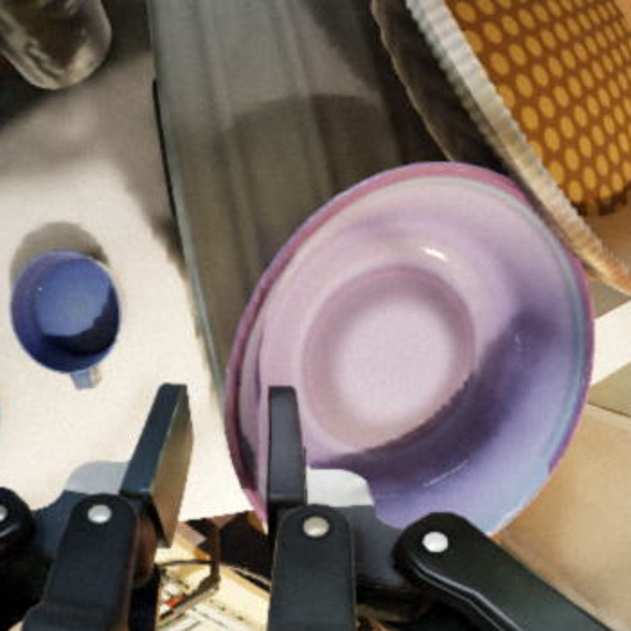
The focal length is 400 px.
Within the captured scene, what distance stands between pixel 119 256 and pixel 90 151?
10.9 centimetres

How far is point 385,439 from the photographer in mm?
140

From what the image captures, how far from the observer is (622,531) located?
1.018m

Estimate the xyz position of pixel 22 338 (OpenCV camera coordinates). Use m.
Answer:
(-0.255, 0.029, 0.291)

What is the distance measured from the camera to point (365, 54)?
127 mm

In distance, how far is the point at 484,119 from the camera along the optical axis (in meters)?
0.087

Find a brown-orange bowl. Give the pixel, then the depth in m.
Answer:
(527, 53), 0.138 m

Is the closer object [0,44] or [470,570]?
[470,570]

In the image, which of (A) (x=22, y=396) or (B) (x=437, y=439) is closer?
(B) (x=437, y=439)

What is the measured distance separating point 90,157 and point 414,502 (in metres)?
0.385

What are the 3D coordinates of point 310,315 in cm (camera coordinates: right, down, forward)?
(-0.2, 0.0, 12.7)

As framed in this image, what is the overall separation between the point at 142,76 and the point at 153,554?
41.1cm

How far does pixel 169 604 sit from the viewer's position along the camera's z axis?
20.36 inches

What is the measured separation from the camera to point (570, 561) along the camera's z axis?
4.181 ft

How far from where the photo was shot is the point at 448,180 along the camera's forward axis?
97 millimetres

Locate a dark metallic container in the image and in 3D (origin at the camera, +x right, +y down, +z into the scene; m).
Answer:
[53, 13], at (-0.196, -0.225, 0.197)

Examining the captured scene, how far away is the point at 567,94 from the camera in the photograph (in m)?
0.146

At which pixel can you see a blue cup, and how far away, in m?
[63,306], 0.334 m

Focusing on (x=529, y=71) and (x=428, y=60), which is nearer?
(x=428, y=60)

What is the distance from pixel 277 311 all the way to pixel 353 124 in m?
0.070
